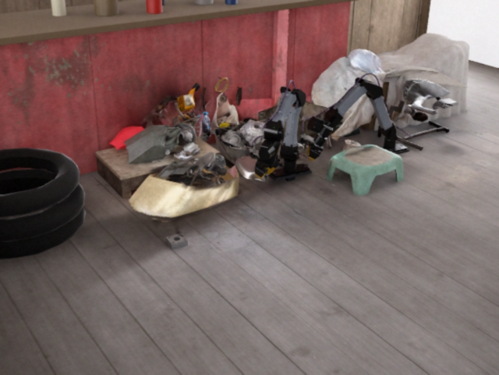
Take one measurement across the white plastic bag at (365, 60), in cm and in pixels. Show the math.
Real span ≈ 19.4 cm
Endpoints: (348, 55), (381, 65)
Span in pixels = √((381 − 348)² + (65 − 55)²) = 34 px
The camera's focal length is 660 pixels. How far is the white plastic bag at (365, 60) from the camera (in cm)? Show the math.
Distance from the camera = focal length × real span / span in pixels = 660 × 19.4 / 34 = 376.6 cm
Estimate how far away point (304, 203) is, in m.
3.056
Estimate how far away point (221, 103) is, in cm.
360.3
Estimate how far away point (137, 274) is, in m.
2.512
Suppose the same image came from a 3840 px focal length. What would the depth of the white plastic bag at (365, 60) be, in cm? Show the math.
Distance from the camera = focal length × real span / span in pixels = 3840 × 19.4 / 34 = 2191.1 cm
